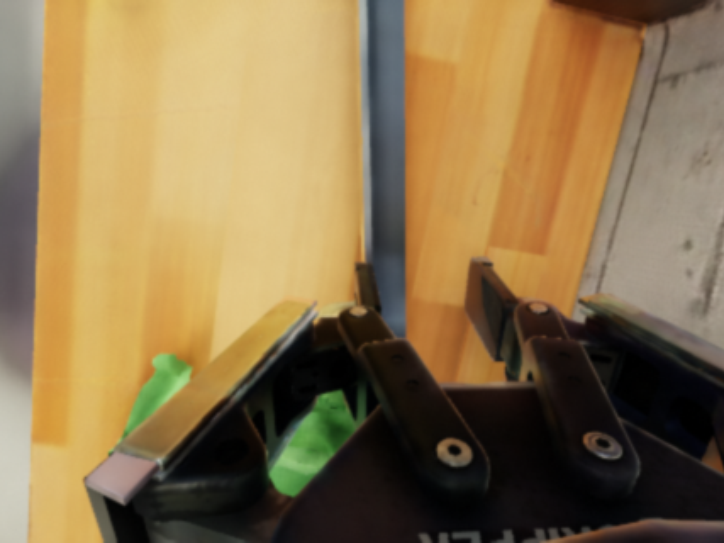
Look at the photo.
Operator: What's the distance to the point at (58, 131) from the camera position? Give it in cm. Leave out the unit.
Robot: 18.3
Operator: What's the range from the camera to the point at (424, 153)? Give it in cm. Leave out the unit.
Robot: 19.5
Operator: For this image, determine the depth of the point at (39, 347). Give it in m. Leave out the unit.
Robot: 0.201
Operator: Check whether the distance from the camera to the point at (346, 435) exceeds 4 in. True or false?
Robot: true
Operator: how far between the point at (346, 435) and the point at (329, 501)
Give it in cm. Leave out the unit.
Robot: 13.8
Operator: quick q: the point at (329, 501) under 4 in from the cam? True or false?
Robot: true
